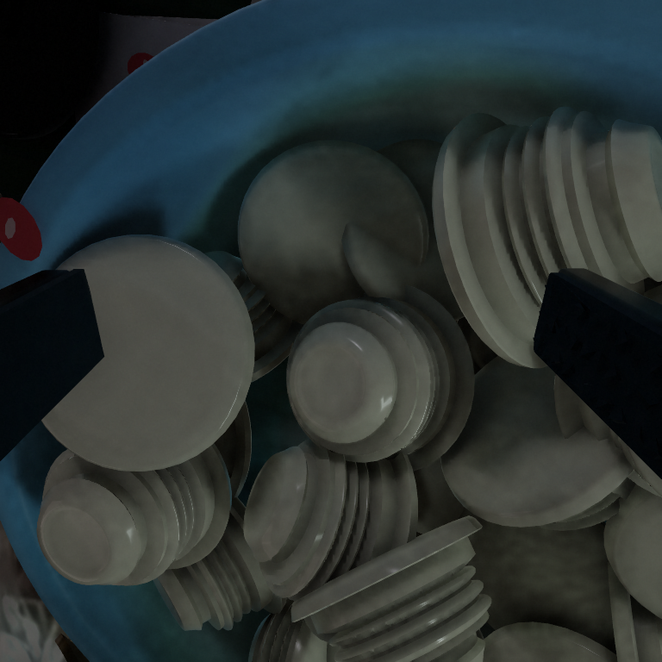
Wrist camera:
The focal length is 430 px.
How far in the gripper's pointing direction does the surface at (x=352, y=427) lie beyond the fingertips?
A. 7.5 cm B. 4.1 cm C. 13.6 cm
B
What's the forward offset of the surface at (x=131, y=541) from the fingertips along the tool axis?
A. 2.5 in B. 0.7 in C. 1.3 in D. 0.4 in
C
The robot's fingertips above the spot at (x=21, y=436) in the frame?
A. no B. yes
B
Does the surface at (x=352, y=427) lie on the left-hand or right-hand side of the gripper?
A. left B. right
B
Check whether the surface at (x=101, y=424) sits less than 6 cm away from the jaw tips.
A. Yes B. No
B
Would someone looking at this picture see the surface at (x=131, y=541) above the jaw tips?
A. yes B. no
B
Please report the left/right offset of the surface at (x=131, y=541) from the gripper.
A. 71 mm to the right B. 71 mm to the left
B
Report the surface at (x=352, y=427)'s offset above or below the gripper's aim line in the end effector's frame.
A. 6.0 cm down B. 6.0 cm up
A
